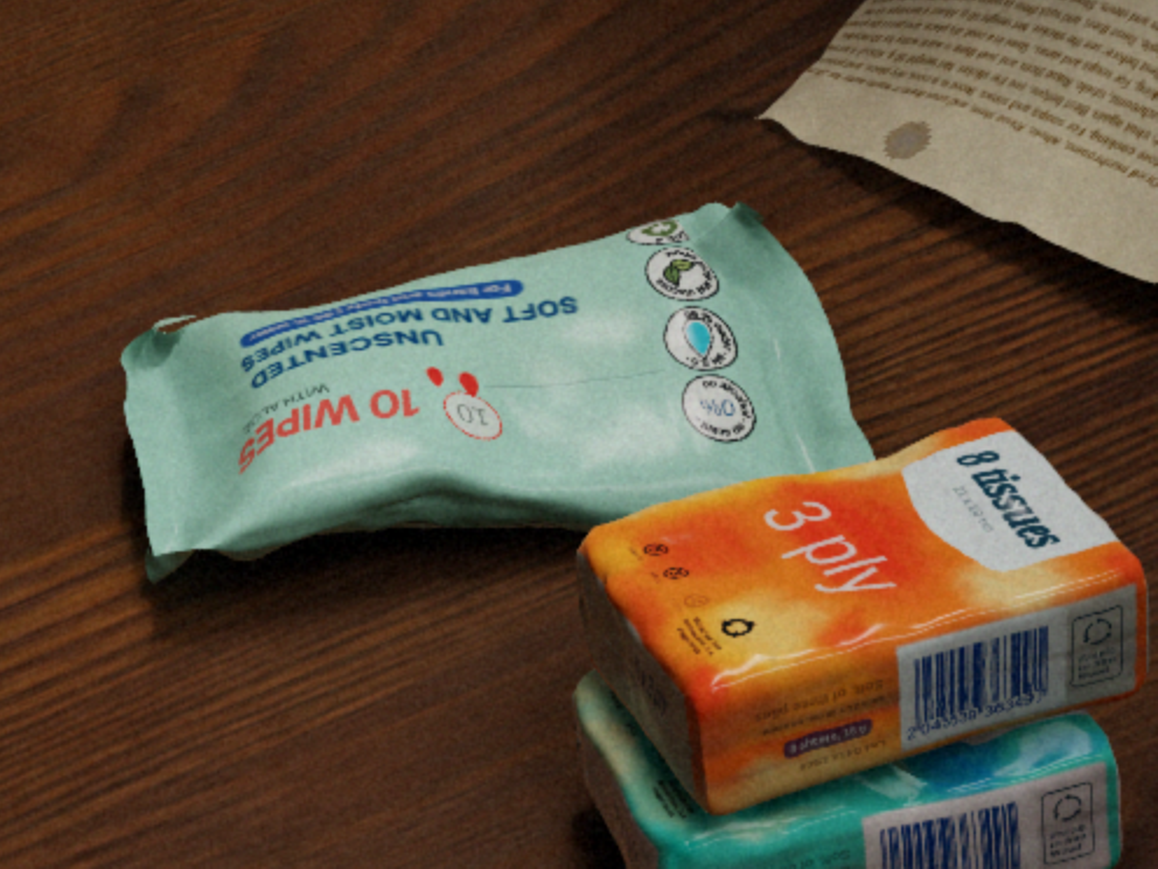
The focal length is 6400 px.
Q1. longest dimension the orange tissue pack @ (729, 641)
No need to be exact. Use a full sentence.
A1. The overall length of the orange tissue pack @ (729, 641) works out to 8 cm.

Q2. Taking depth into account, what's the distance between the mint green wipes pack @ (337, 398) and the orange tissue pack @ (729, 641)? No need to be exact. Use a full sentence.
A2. Measured in 3D, the distance from the mint green wipes pack @ (337, 398) to the orange tissue pack @ (729, 641) is 13 cm.

